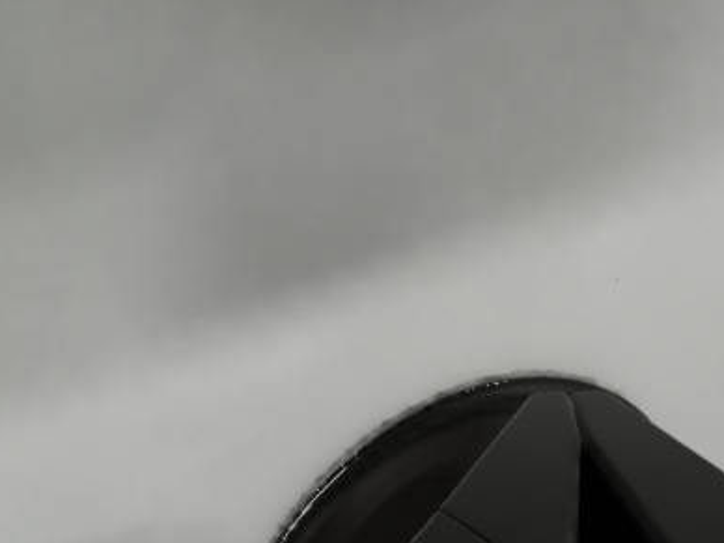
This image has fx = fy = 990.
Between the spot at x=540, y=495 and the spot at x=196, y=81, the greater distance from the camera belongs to the spot at x=196, y=81.
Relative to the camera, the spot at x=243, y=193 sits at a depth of 14 cm.
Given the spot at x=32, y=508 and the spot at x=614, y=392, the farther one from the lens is the spot at x=614, y=392.
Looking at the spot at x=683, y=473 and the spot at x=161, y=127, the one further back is the spot at x=161, y=127.
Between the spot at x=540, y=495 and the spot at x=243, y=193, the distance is 7 cm.
